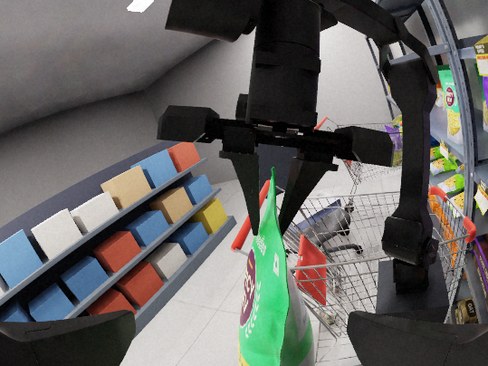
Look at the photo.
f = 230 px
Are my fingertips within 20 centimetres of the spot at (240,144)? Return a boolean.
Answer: true
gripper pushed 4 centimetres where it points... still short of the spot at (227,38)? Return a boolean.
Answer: true
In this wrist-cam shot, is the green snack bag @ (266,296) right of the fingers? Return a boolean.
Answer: true
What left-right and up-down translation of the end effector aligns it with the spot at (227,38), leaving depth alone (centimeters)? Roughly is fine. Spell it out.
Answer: left one centimetre; up seventeen centimetres
